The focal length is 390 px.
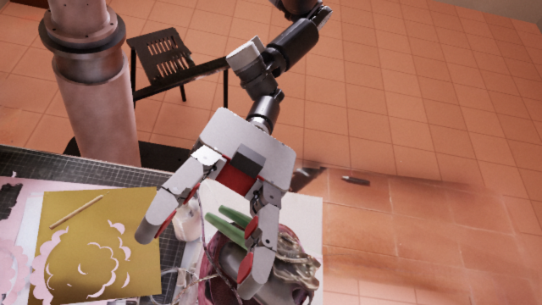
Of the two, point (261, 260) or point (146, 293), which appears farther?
point (146, 293)

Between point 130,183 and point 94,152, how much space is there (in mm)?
294

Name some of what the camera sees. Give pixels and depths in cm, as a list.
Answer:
- black seat (149, 69): 145.3 cm
- pink spiral paper cutout (14, 249): 66.6 cm
- black cutting mat (82, 173): 77.9 cm
- pink paper sheet (9, 225): 68.9 cm
- white paper sheet (35, 207): 71.6 cm
- green handled pliers (301, 268): 60.4 cm

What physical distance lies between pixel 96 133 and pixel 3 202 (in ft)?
0.927

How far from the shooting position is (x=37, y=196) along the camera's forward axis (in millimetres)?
730

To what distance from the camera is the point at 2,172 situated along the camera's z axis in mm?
748

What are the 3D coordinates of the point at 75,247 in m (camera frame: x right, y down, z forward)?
(-0.342, 0.167, 0.686)

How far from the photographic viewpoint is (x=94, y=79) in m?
0.834

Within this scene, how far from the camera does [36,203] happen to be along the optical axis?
72.1 centimetres

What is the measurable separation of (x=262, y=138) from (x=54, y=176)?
0.444m

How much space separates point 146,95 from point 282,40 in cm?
77.2

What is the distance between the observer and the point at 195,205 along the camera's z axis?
2.228 feet

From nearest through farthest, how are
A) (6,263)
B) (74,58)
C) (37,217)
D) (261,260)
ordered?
(261,260), (6,263), (37,217), (74,58)

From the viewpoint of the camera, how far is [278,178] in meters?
0.551

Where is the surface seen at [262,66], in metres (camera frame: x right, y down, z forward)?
(-0.015, -0.158, 0.721)

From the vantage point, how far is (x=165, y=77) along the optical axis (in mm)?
1442

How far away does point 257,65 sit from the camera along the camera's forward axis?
713 millimetres

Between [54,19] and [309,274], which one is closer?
[309,274]
